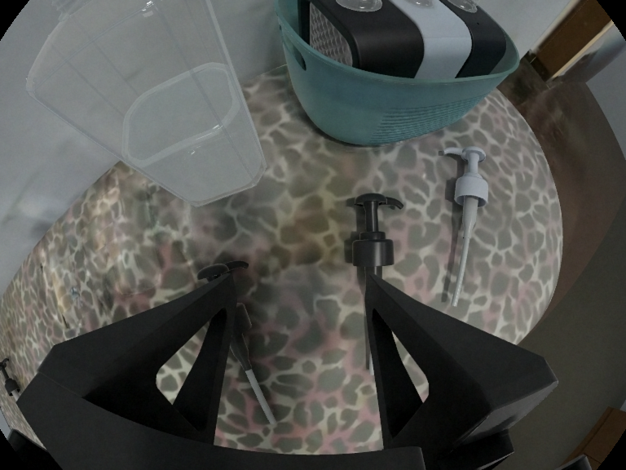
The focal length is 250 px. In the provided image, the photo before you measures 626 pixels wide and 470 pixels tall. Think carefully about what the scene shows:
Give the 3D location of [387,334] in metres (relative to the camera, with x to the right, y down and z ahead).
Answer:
(0.027, 0.037, 0.086)

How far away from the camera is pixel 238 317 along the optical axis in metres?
0.16

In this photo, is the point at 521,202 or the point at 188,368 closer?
the point at 188,368

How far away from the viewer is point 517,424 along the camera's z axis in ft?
2.40

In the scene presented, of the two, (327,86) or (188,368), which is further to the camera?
(188,368)

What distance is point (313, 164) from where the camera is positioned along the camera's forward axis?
21.0 cm

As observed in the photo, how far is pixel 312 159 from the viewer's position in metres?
0.21

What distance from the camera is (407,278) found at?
0.642 feet

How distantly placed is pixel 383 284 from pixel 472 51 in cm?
18.5

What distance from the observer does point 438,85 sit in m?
0.12

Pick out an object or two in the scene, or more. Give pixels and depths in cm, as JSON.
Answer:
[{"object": "teal plastic basket", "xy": [353, 112], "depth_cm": 15.5}]

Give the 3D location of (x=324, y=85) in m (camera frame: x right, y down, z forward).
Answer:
(0.007, -0.094, 0.140)

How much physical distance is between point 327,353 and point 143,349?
0.551 ft

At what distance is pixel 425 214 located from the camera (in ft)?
0.67

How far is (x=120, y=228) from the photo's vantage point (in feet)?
0.66

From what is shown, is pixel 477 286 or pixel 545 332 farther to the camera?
pixel 545 332

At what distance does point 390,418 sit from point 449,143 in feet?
0.79

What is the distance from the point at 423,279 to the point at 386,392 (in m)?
0.14
